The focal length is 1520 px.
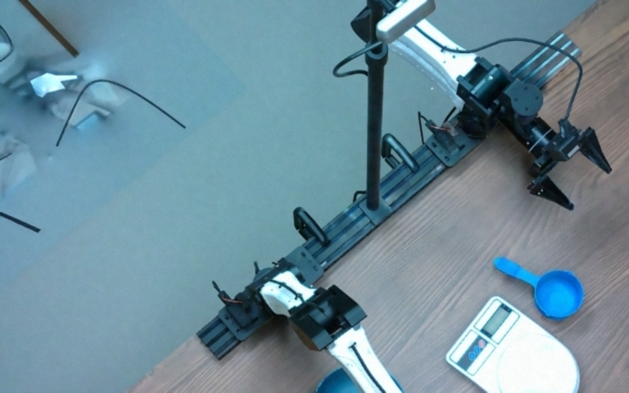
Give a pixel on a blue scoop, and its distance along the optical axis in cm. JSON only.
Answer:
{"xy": [558, 291], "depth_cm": 275.2}

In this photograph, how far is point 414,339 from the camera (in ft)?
8.96

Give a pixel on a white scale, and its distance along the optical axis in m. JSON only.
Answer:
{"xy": [521, 348], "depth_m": 2.685}

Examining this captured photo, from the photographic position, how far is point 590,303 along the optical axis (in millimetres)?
2747

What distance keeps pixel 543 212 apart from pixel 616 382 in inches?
13.31

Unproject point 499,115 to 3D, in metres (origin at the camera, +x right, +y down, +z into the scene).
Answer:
(0.321, -0.142, 2.637)

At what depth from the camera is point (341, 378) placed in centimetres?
268.7

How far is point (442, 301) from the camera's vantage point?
2.75 metres

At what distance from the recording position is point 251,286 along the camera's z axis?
8.550ft

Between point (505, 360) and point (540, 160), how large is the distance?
1.197 ft

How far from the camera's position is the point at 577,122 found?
285.3 cm

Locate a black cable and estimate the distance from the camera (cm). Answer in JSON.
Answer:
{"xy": [362, 71], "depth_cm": 218.7}

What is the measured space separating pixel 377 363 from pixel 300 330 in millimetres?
127

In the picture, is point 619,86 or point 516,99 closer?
point 516,99

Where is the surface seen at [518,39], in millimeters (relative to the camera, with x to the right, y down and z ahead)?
(352, -271, 2625)

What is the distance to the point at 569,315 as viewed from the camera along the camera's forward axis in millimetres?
2700

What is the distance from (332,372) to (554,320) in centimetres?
42.0

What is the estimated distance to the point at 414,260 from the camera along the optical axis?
2.78 metres

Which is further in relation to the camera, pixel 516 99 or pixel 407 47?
pixel 407 47
